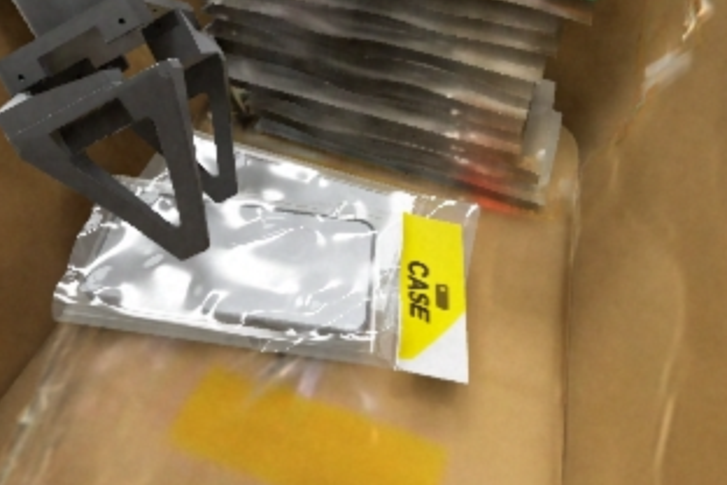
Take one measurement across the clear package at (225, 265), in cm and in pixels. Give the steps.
Physical span ~ 21.5 cm
Endpoints: (74, 242), (465, 302)
Span in the image = sqrt((465 - 74)**2 + (302 - 242)**2) = 396 px
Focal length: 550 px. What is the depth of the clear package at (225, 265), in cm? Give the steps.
Distance from the camera = focal length * physical span / span in the image = 550 * 21.5 / 396 = 29.9 cm
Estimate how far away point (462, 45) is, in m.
0.307
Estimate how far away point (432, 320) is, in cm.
29.1
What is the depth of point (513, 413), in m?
0.296
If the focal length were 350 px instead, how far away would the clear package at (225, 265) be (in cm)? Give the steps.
Distance from the camera = focal length * physical span / span in the image = 350 * 21.5 / 396 = 19.0 cm
